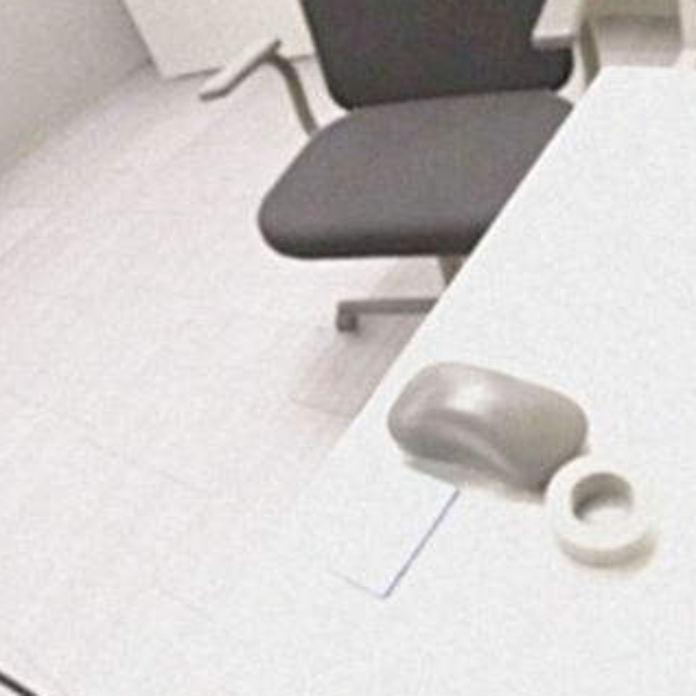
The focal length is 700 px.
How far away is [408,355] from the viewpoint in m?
0.43

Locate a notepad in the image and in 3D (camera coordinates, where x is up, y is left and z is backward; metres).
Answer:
(390, 541), at (-0.094, -0.021, -0.331)

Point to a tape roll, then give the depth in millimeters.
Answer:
(565, 535), 289 millimeters

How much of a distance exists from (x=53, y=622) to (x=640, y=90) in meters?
1.36

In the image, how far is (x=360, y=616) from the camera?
0.31m

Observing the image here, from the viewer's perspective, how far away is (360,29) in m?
1.30

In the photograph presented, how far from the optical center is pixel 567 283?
1.442 feet

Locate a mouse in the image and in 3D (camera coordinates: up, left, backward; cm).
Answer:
[484,434], at (-4.1, -6.6, -33.3)

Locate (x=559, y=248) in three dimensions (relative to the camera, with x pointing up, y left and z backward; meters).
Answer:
(0.071, -0.145, -0.469)

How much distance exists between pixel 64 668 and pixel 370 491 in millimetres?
1121

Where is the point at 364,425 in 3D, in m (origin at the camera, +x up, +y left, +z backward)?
(-0.045, -0.009, -0.402)

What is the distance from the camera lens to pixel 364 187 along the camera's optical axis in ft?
3.73

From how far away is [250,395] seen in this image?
1592mm

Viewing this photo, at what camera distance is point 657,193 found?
485mm

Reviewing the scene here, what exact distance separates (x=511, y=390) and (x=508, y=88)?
1079 millimetres

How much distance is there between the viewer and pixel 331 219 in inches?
42.79
